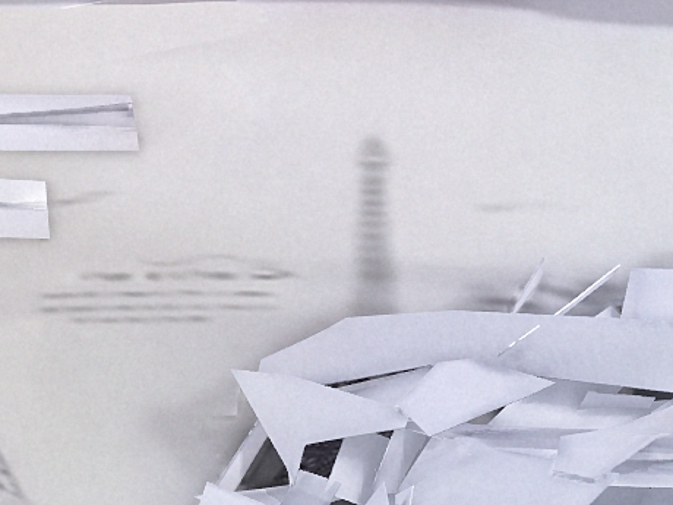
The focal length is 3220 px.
Checking: how far is the spot at pixel (290, 457) from my camera right now?

approximately 2.06 metres

Find the distance between the spot at pixel (400, 438) and the camera.

approximately 2.06 metres

How far does the spot at pixel (463, 313) sit from the spot at pixel (444, 423)?

approximately 0.10 metres

From this vantage point, how far off is the spot at pixel (618, 407)?

approximately 2.12 metres

The spot at pixel (400, 438) is how far from the spot at pixel (442, 438)?

approximately 0.03 metres

What's the distance between the spot at pixel (359, 376) and the spot at pixel (618, 407)?

approximately 0.17 metres

How far does the spot at pixel (444, 423) lie from the point of view of this shot?

approximately 2.04 metres

